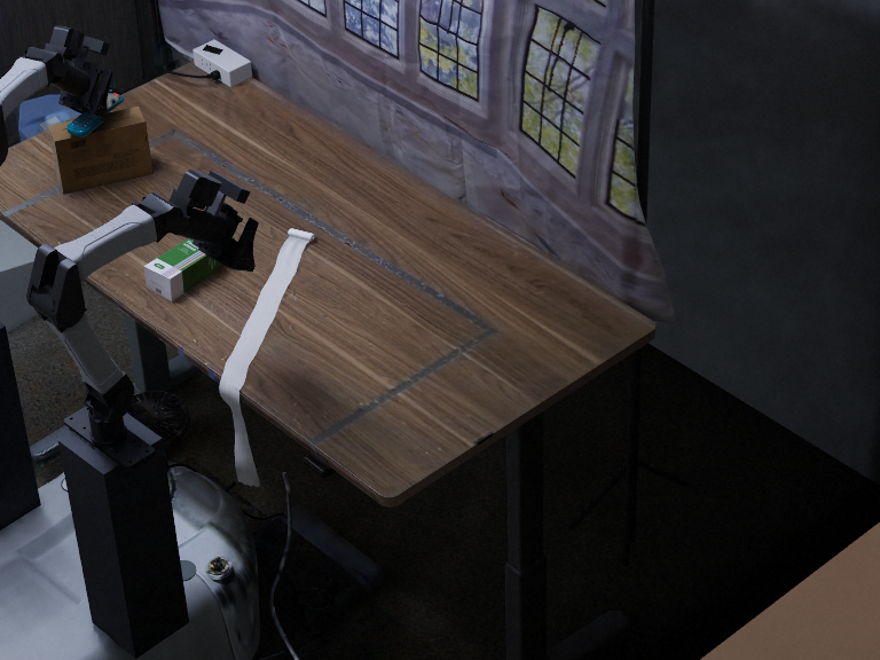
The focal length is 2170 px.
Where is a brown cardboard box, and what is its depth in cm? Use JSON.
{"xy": [127, 146], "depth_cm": 473.0}
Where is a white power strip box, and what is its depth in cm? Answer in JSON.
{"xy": [237, 69], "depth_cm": 505.2}
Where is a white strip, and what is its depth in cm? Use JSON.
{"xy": [251, 332], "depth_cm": 434.8}
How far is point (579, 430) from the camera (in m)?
5.380
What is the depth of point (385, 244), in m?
4.568
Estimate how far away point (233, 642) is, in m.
4.635
